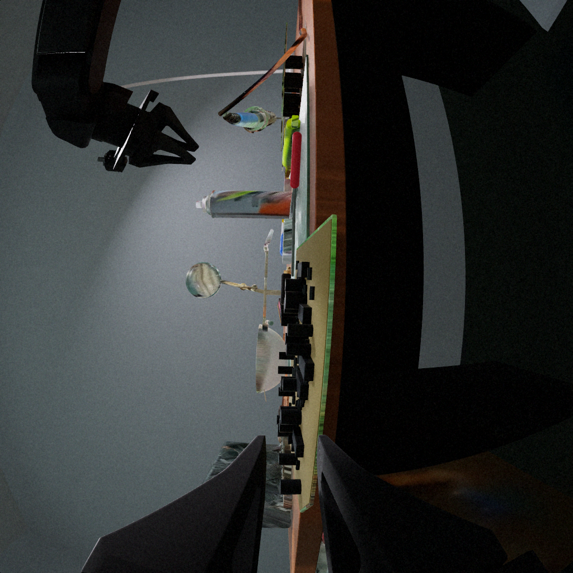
Which sits closer to the camera, the blue soldering iron at (255, 117) or the circuit board at (305, 327), in this frame?
Answer: the circuit board
Which sits closer to the camera, the spot at pixel (381, 165) or the spot at pixel (499, 411), in this frame?
Answer: the spot at pixel (499, 411)
Which sits closer to the camera, the spray can at (261, 203) or the spot at pixel (395, 132), in this frame?
Answer: the spray can at (261, 203)
Which sits closer to the camera, the spot at pixel (239, 215) or the spot at pixel (355, 144), in this frame?
Answer: the spot at pixel (239, 215)
What's the distance to the spot at pixel (361, 91) from the camera position?
Answer: approximately 75.8 cm
